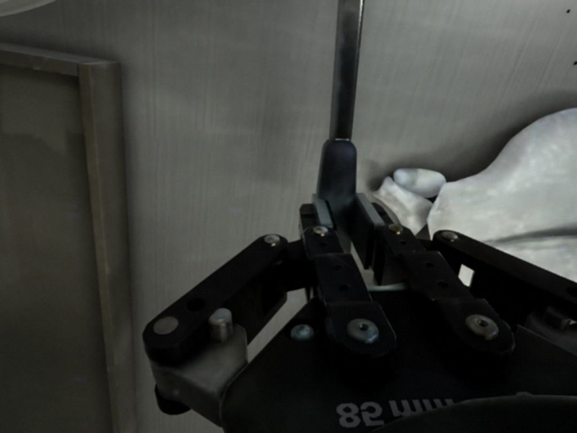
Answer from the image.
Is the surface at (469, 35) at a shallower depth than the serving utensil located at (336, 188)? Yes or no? No
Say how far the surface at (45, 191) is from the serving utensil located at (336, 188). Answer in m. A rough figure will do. 0.19 meters
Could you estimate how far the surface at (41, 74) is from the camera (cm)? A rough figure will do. 19 centimeters
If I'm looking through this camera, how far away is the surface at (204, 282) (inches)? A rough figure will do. 4 inches
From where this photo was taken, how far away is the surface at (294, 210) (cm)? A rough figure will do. 23 centimeters
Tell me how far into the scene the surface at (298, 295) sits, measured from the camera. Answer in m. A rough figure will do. 0.27 meters
